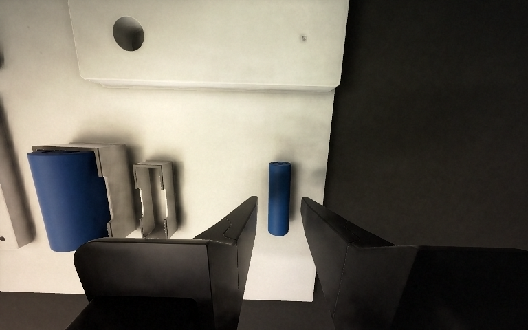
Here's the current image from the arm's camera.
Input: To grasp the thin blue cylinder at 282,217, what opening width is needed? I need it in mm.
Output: 15 mm
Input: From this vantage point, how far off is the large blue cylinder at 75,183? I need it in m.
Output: 0.098 m
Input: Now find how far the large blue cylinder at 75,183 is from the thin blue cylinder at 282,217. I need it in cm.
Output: 12.2 cm
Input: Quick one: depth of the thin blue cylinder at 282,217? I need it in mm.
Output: 115 mm
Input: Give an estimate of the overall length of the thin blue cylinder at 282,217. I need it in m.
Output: 0.051 m
